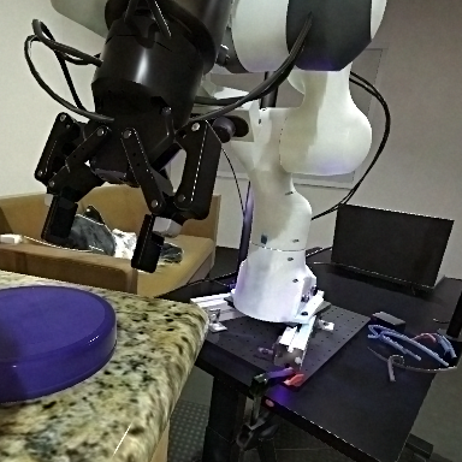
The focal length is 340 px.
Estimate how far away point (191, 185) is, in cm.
21.4
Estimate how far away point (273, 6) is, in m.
0.279
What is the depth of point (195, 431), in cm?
146.0
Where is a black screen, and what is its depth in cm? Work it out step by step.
Pixel: (400, 258)
Endpoints: (385, 280), (396, 210)
Apparent size = √((396 − 385)² + (280 − 210)²) = 71 px
Real size ≈ 24.8 cm
Depth = focal length × real size / apparent size = 340 × 24.8 / 71 = 118.8 cm
